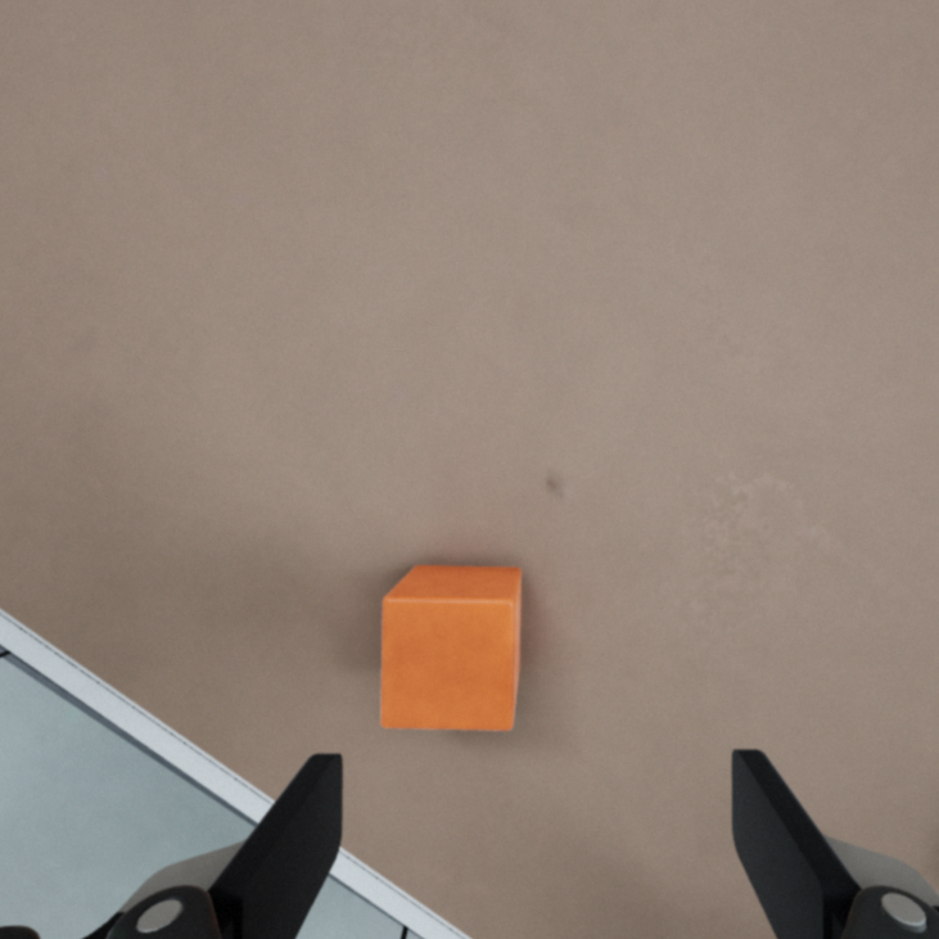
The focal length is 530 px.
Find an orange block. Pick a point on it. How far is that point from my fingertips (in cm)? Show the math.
Where the fingertips would meet: at (538, 760), depth: about 12.8 cm
Orange block: at (442, 654), depth: about 19.5 cm
Ahead = object depth - fingertip depth = 19.5 - 12.8 = 6.7 cm
Right of the fingertips: about -3.6 cm
Down from the fingertips: about 0.2 cm
Distance = sqrt(ahead^2 + right^2 + down^2) = sqrt(6.7^2 + (-3.6)^2 + 0.2^2) = 7.6 cm
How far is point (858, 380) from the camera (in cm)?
24.4
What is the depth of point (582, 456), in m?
0.24
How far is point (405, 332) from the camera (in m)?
0.24
